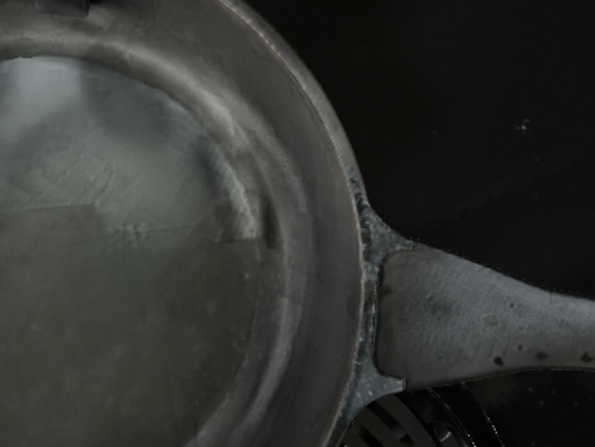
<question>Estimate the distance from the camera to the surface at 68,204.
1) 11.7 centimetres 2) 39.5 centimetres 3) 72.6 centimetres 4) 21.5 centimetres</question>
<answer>2) 39.5 centimetres</answer>
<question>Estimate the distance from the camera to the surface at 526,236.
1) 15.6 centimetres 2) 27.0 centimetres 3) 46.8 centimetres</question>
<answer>3) 46.8 centimetres</answer>
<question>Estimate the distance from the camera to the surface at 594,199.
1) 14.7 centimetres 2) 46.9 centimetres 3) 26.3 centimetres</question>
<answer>2) 46.9 centimetres</answer>
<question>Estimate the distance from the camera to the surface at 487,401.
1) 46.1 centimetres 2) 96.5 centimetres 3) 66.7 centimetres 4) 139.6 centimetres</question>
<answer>1) 46.1 centimetres</answer>
